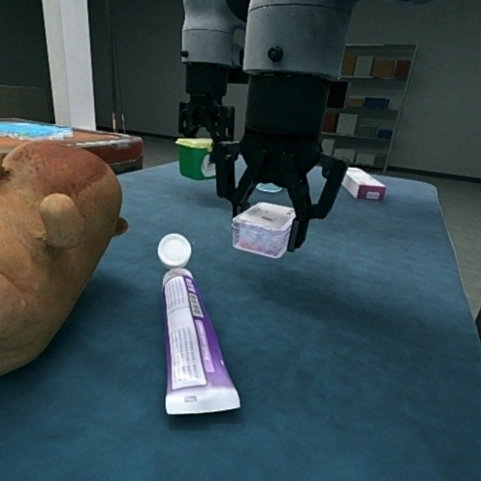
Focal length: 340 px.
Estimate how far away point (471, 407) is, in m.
0.244
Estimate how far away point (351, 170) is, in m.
0.912
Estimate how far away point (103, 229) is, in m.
0.297
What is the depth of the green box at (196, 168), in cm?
61.8
